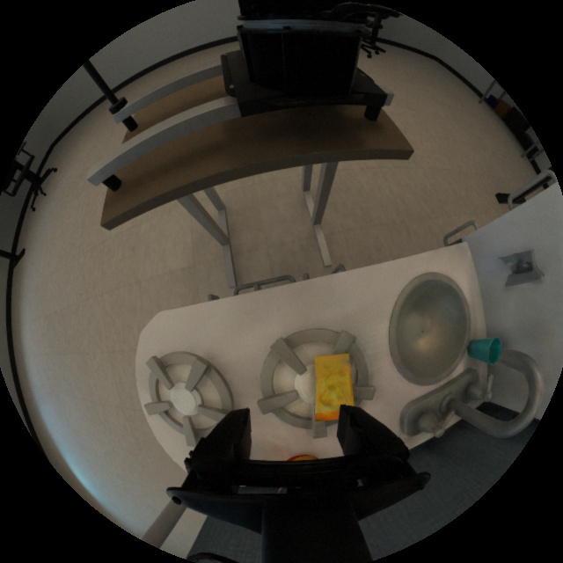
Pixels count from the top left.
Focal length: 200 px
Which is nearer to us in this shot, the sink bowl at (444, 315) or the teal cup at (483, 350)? the teal cup
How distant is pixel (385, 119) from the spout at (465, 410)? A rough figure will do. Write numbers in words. thirty-nine centimetres
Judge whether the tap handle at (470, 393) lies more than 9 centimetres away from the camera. yes
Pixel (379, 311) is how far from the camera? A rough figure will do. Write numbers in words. twenty-three centimetres
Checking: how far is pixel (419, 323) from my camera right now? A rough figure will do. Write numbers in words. twenty-eight centimetres
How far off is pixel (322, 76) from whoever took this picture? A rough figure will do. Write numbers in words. nine centimetres
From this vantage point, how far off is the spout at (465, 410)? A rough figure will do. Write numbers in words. fourteen centimetres
